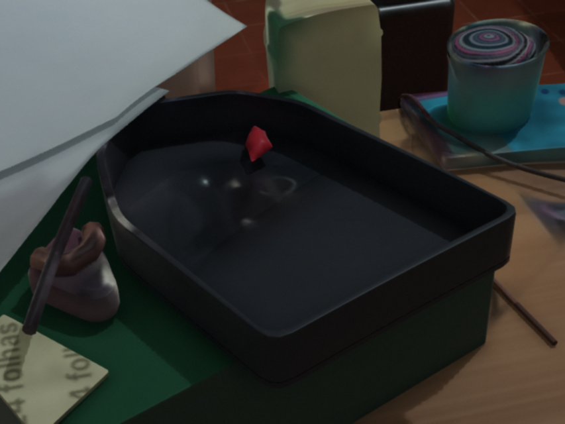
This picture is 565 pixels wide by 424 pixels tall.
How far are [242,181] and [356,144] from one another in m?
0.072

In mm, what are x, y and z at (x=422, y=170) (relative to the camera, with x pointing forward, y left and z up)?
(617, -81, 24)

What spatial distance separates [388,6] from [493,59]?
0.619 metres

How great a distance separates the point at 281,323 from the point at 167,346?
0.059m

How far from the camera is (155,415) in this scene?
0.518m

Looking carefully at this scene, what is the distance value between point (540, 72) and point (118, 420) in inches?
19.37

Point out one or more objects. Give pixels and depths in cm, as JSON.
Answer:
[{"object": "black tray", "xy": [349, 203], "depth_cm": 63.4}, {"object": "thin dark rod", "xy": [46, 264], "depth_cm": 55.2}, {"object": "cream paper note", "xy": [22, 375], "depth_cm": 52.5}, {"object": "small red block", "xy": [262, 142], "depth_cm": 66.4}]

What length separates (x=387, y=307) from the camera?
539mm

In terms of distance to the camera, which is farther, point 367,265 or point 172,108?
point 172,108

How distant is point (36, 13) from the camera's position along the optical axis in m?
0.717

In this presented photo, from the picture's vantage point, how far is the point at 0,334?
21.64 inches

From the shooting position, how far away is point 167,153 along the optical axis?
0.676m

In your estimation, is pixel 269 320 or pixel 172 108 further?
pixel 172 108

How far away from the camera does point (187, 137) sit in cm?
69.0

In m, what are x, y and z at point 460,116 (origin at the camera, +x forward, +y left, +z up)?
(0.865, -0.143, 0.076)

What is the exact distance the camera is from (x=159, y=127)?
67.8cm

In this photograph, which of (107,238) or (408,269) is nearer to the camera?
(408,269)

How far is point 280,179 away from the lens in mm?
657
